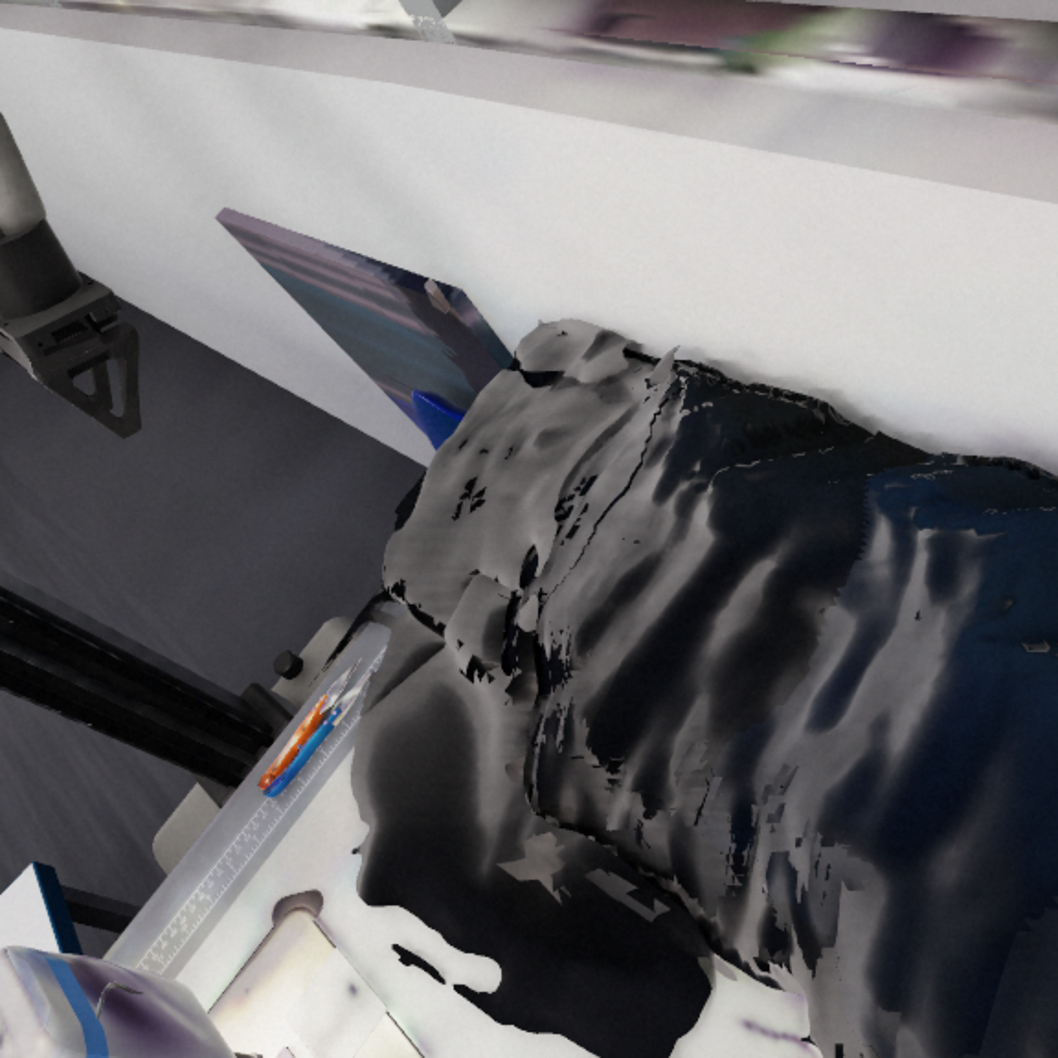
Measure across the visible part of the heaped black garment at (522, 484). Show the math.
Actual size ≈ 33.2 cm
Endpoints: (383, 699), (620, 334)
Apparent size = √((620 - 383)² + (699 - 334)²) = 435 px
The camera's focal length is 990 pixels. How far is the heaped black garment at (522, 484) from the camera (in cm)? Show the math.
Distance from the camera = focal length · actual size / apparent size = 990 · 33.2 / 435 = 75.6 cm
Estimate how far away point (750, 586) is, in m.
0.55
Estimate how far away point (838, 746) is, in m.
0.48
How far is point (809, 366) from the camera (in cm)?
63.4
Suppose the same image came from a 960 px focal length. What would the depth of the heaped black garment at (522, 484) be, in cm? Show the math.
Distance from the camera = focal length · actual size / apparent size = 960 · 33.2 / 435 = 73.3 cm
